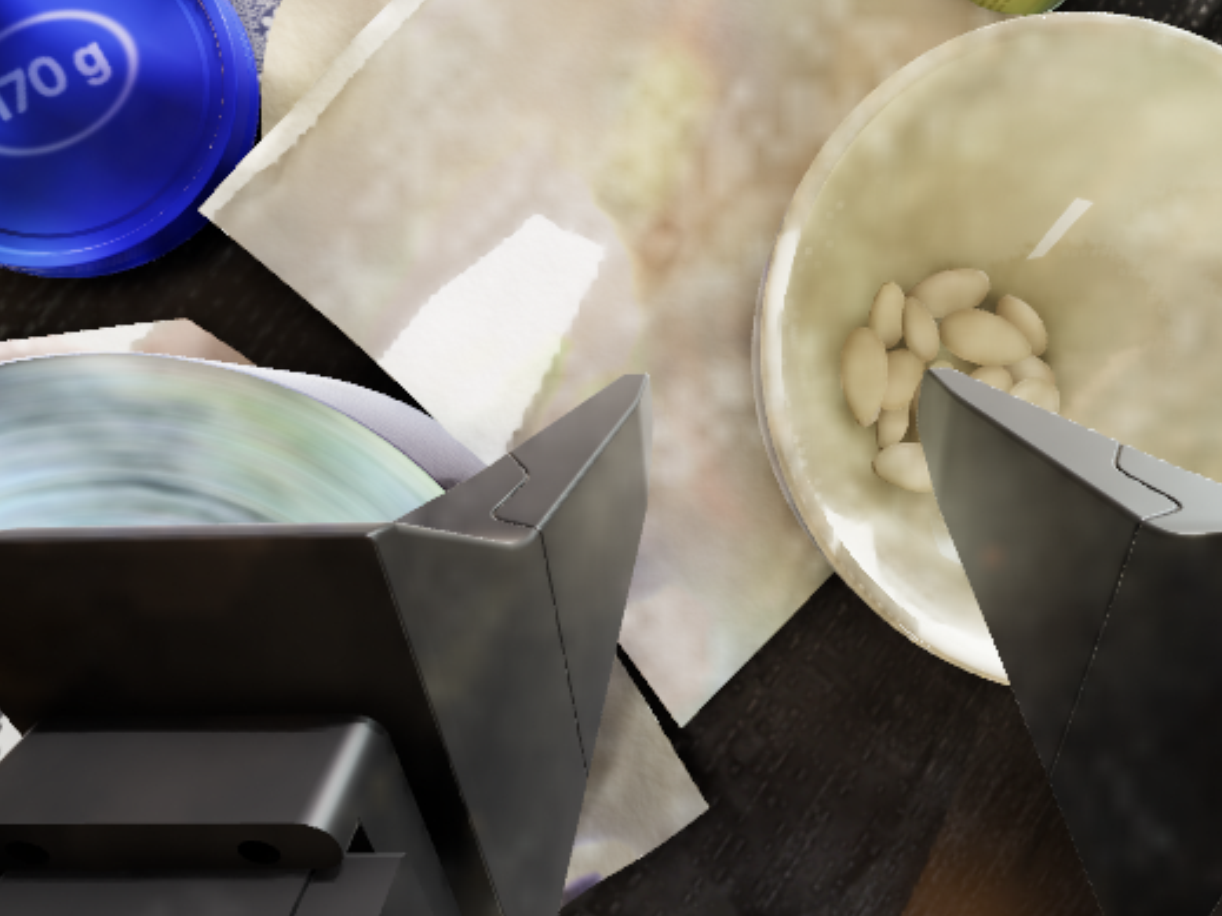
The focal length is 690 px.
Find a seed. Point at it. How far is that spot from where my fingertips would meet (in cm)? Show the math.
Where the fingertips would meet: at (785, 401), depth ≈ 11.3 cm
Seed: at (957, 293), depth ≈ 16.8 cm
Ahead = object depth − fingertip depth = 16.8 − 11.3 = 5.5 cm
Right of the fingertips ≈ 4.8 cm
Down from the fingertips ≈ -2.7 cm
Total distance = √(ahead² + right² + down²) = √(5.5² + 4.8² + (-2.7)²) = 7.8 cm
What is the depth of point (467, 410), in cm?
16.2
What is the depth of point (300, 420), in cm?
12.0
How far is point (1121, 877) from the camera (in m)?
0.067
